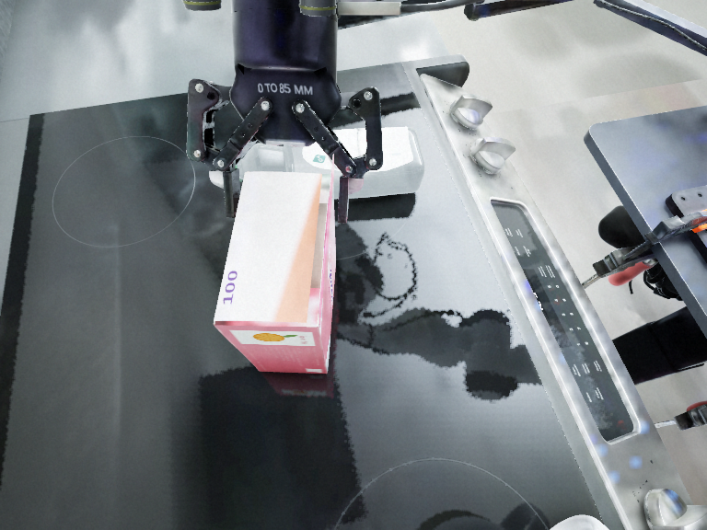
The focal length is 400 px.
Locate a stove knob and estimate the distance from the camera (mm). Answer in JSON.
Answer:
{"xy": [485, 157], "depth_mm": 507}

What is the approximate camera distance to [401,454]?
0.357 m

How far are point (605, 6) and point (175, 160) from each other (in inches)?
26.68

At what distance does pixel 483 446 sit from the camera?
361 millimetres

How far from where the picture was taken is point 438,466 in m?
0.353

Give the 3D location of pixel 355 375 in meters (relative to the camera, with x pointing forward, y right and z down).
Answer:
(0.386, 0.002, 0.108)

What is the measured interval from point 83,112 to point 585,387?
69.2cm

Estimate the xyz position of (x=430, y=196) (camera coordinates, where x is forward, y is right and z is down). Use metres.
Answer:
(0.483, 0.093, -0.083)

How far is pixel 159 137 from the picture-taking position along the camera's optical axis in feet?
1.683

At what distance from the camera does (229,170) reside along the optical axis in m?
0.320

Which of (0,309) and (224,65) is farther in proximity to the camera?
(224,65)

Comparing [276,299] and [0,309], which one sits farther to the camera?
[0,309]

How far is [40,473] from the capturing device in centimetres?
34.3

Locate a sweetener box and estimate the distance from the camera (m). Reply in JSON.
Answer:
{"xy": [295, 307], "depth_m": 0.256}

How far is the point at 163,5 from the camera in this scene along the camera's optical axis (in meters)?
0.645

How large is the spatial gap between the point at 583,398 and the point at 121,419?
43.5 centimetres

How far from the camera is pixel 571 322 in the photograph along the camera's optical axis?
0.455m

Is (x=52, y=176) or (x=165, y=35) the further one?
(x=165, y=35)

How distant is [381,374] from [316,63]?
0.903 feet
